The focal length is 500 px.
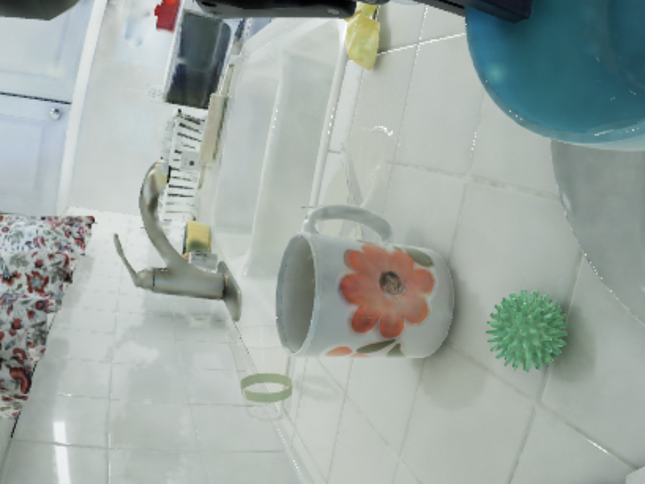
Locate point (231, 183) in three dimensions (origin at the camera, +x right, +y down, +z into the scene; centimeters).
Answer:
(-24.9, -15.6, 134.4)

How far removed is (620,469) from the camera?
0.19 meters

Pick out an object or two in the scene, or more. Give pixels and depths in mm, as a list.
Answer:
- green ball [519, 341]: 226 mm
- white flower mug [396, 292]: 312 mm

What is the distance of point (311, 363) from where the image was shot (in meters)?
0.56

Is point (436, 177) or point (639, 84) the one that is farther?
point (436, 177)

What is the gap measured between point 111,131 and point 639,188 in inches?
74.51

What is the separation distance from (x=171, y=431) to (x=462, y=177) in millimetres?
471

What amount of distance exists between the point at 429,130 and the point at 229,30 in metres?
1.14

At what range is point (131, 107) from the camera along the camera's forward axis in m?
1.78

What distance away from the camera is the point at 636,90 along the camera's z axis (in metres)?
0.12

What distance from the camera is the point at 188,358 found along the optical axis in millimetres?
796

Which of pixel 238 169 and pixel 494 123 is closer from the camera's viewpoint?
pixel 494 123

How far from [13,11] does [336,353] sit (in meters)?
0.26

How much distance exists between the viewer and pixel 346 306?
29.8 cm

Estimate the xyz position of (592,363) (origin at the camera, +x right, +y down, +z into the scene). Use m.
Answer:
(0.131, 0.061, 0.217)

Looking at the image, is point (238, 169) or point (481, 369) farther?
point (238, 169)

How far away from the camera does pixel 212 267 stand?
118.6cm

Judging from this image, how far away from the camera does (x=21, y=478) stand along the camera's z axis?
417 mm
